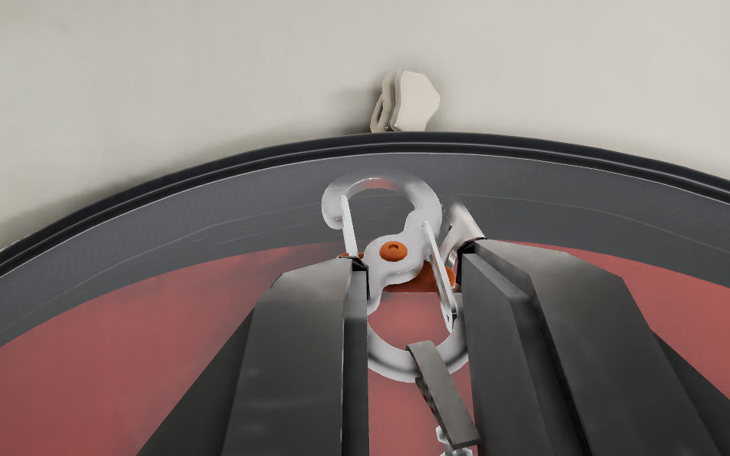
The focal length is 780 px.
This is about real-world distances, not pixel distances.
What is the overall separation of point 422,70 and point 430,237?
0.161 ft

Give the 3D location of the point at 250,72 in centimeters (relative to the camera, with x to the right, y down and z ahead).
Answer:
(-1.9, -2.6, 12.8)

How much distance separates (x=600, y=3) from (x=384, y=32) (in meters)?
0.038

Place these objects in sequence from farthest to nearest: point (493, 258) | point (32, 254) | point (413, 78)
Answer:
point (413, 78) → point (32, 254) → point (493, 258)

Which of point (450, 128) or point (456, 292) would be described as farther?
point (450, 128)

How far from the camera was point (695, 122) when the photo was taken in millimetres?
126

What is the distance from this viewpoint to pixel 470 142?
9.8 centimetres

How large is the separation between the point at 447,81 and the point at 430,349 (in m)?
0.065

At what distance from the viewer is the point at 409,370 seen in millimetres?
75

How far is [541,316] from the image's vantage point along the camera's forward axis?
45mm

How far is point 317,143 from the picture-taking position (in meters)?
0.099

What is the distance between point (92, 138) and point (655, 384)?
10.5 cm

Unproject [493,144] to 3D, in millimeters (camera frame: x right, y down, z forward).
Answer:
(16, -10, 98)

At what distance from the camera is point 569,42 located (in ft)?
0.430

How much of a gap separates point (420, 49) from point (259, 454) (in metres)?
0.103

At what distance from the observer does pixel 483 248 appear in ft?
0.231

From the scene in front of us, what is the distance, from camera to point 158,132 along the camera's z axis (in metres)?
0.124

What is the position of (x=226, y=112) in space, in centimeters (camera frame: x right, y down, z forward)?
(-2.2, -1.9, 12.5)

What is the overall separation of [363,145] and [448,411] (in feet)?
0.139

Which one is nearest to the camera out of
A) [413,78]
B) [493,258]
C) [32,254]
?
[493,258]

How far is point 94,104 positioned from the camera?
0.125 meters

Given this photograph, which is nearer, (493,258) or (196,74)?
(493,258)

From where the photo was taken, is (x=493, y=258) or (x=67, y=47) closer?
(x=493, y=258)
